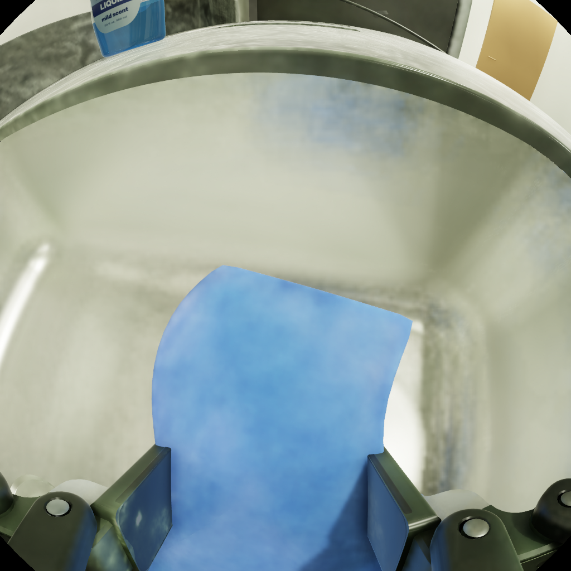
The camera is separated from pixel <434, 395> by 138 millimeters.
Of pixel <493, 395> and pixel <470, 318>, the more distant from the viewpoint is pixel <470, 318>.
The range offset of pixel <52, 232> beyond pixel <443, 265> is 39 millimeters.
